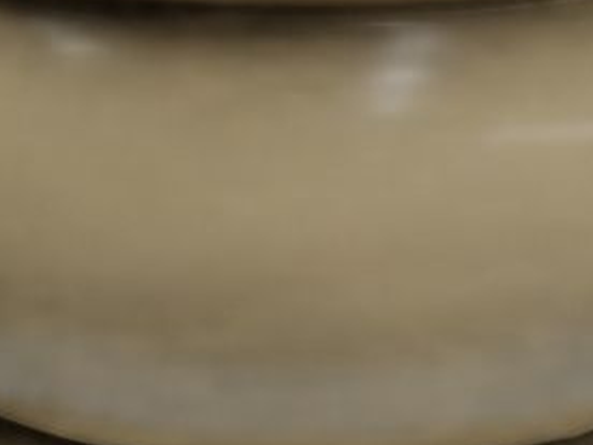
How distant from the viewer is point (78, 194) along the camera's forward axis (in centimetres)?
9.4

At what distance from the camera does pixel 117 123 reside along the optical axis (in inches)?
3.68

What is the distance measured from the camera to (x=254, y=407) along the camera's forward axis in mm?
99

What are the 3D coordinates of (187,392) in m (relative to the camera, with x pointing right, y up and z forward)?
(-0.007, -0.010, 0.099)

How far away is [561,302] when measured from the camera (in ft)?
0.314

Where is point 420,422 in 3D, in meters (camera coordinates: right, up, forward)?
(0.008, -0.012, 0.101)

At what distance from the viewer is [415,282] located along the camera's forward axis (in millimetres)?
93

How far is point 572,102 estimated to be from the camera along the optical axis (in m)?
0.093

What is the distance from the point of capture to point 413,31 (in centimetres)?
9.3

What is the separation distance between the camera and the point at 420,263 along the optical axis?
93mm

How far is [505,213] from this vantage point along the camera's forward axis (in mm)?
93
